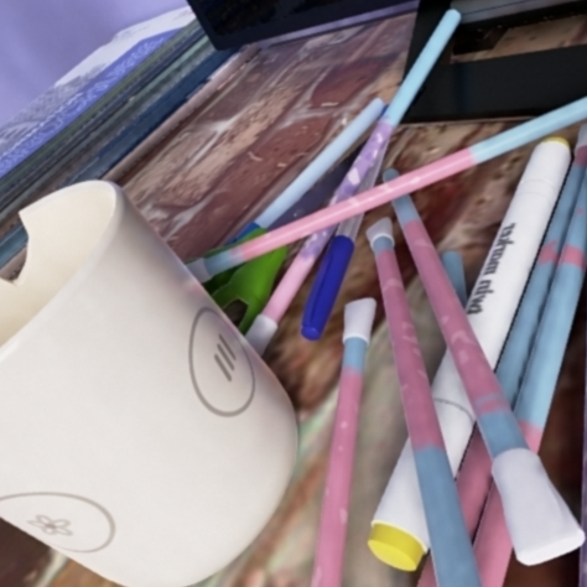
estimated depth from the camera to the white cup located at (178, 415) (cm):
13.2
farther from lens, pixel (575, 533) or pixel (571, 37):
pixel (571, 37)
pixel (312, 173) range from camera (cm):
27.6
